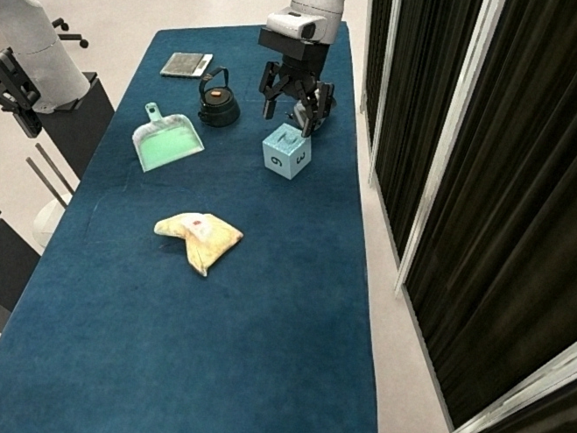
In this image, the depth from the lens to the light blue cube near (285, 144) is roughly 0.768 m.
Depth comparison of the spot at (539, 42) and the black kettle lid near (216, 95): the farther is the black kettle lid near (216, 95).
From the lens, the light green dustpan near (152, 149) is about 0.886 m away.
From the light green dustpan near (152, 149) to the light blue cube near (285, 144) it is 0.326 m.
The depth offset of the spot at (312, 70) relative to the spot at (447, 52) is -0.184 m.
